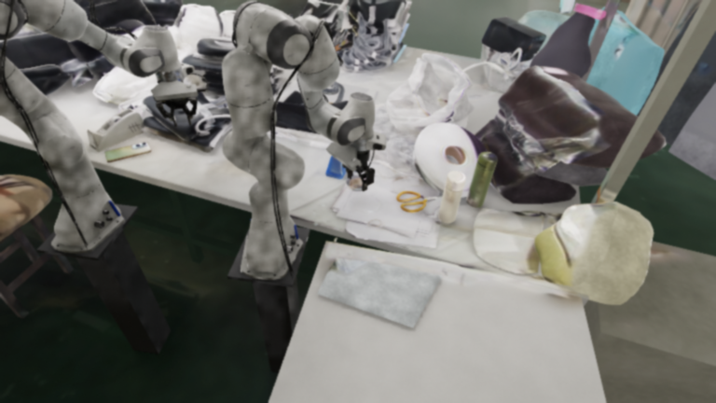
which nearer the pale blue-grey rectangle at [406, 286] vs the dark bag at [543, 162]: The pale blue-grey rectangle
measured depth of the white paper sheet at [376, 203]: 1.52 m
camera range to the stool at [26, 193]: 1.76 m
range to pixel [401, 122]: 1.66 m
